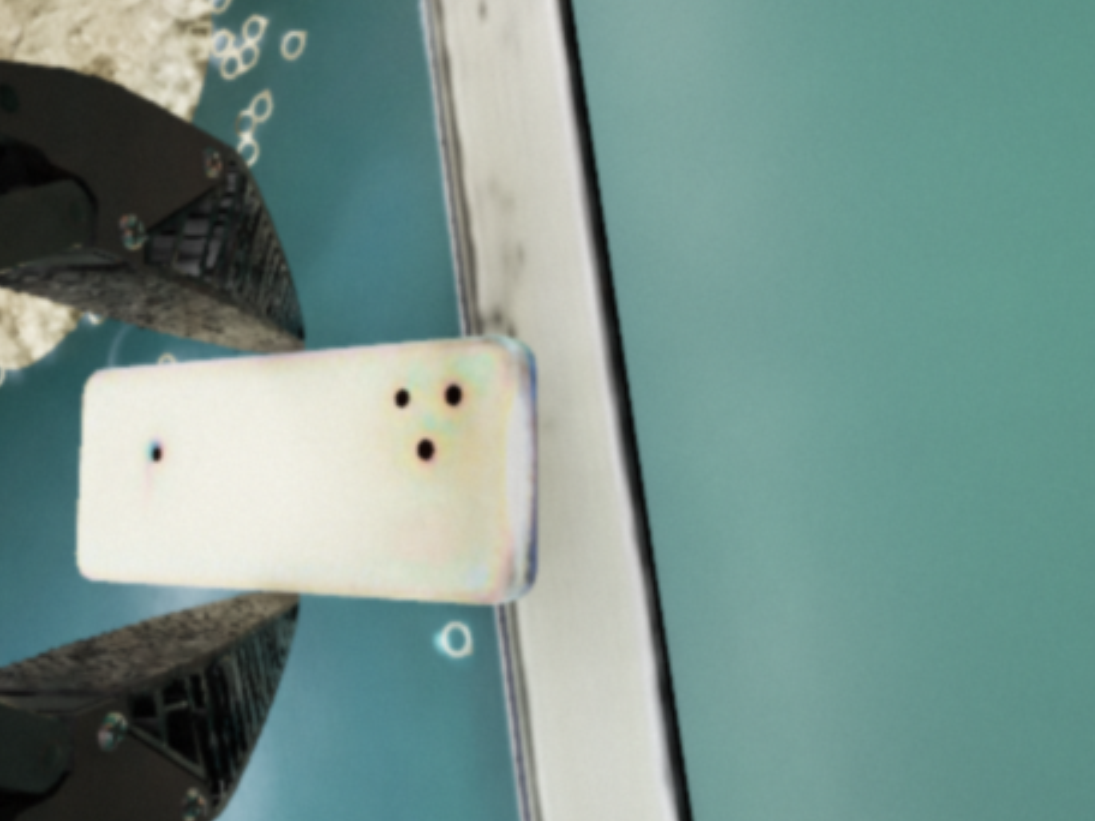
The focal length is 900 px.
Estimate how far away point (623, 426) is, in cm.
21.4
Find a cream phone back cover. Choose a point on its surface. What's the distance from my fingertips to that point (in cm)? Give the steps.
Where the fingertips would meet: at (288, 471), depth: about 19.5 cm
Cream phone back cover: at (351, 493), depth: about 17.8 cm
Ahead = object depth - fingertip depth = 17.8 - 19.5 = -1.7 cm
Right of the fingertips: about 1.9 cm
Down from the fingertips: about 0.3 cm
Straight-line distance = sqrt(ahead^2 + right^2 + down^2) = sqrt((-1.7)^2 + 1.9^2 + 0.3^2) = 2.6 cm
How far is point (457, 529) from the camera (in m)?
0.167
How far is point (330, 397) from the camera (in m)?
0.182
